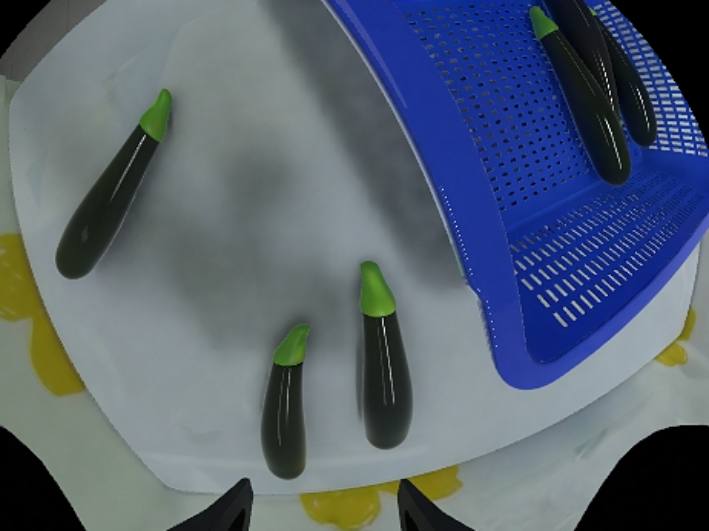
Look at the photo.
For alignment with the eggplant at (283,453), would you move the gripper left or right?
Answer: left
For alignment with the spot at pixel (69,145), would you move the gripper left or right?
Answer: left
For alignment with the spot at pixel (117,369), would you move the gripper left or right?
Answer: left
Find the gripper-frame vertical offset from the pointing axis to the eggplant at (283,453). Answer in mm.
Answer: down 67 millimetres
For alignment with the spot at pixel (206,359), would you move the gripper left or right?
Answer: left
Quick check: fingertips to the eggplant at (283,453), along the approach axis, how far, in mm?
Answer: approximately 96 millimetres
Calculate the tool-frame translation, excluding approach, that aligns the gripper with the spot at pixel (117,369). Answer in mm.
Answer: left 232 millimetres, down 16 millimetres
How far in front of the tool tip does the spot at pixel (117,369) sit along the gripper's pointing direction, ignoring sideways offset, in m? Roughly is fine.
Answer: approximately 0.13 metres
